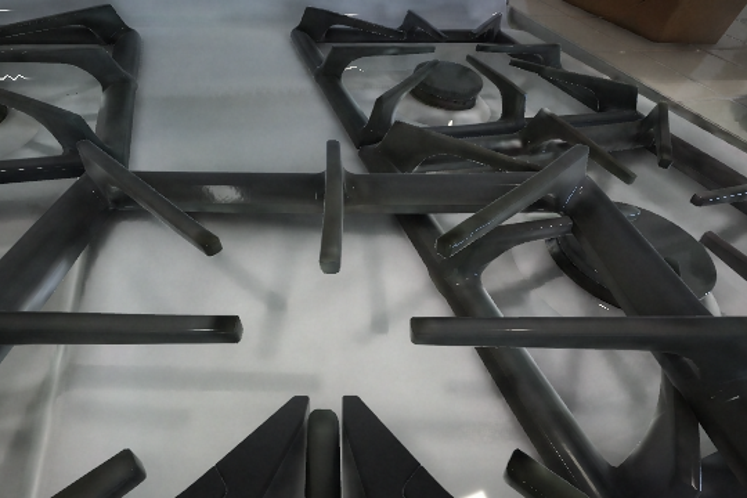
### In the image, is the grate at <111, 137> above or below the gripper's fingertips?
above

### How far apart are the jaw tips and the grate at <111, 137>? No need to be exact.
21 centimeters

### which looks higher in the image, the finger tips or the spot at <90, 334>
the spot at <90, 334>

